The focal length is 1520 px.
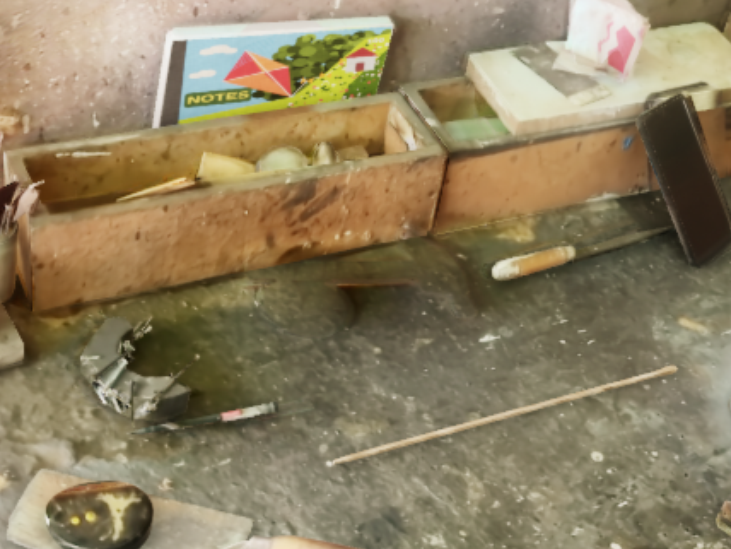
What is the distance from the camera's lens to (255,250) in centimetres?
142.4

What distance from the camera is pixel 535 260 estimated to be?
1.48 meters

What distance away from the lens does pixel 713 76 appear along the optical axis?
1.58m

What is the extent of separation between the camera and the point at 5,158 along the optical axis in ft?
4.42

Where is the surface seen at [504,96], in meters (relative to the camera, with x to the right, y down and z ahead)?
(0.137, -0.175, 1.494)

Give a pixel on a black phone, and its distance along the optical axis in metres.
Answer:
(701, 243), 1.535 metres

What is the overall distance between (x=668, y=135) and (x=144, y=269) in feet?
1.77

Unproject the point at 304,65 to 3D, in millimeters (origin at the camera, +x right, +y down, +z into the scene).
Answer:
(-58, -198, 1448)

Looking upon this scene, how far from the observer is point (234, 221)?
54.59 inches

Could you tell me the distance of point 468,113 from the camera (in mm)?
1575

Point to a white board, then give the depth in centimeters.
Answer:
[687, 45], 161.7 centimeters

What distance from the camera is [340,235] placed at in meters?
1.46

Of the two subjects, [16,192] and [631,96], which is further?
[631,96]

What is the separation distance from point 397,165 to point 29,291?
1.161ft

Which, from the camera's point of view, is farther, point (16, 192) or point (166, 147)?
point (166, 147)

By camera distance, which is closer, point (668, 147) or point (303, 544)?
point (303, 544)

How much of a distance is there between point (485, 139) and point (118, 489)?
515mm

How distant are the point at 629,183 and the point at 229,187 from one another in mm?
470

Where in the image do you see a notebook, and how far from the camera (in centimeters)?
[241,67], 141.6 centimeters

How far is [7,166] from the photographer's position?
1346mm
